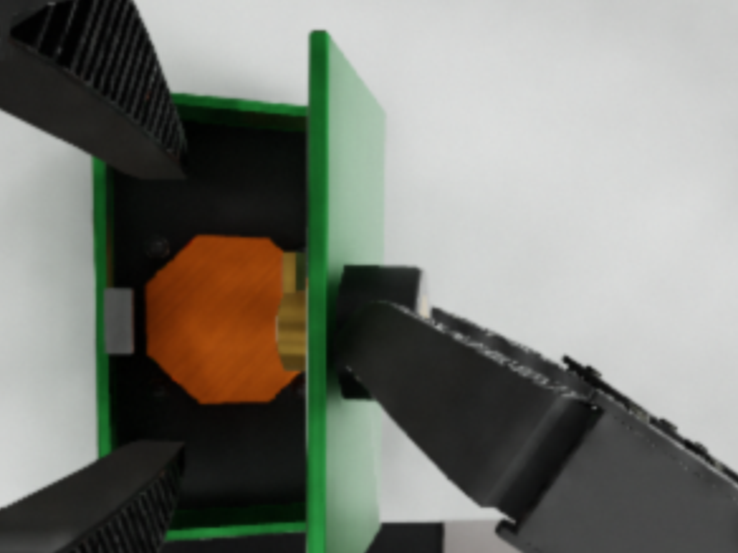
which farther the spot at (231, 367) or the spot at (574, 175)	the spot at (574, 175)
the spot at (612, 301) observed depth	28 centimeters
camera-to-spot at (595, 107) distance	28 centimeters
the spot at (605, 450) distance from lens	13 centimeters
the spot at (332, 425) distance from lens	17 centimeters
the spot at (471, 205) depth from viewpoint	27 centimeters
